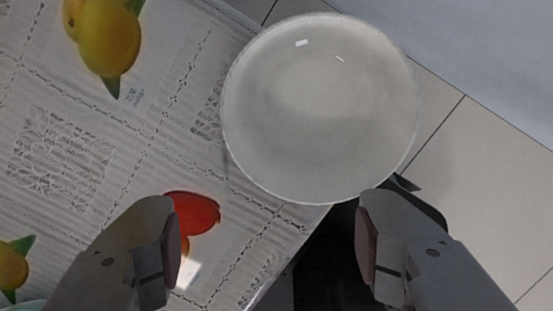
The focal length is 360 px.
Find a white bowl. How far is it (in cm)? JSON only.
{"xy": [328, 106], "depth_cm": 28.0}
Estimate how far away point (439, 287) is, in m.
0.115
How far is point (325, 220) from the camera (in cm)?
85.2
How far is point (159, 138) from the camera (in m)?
0.305
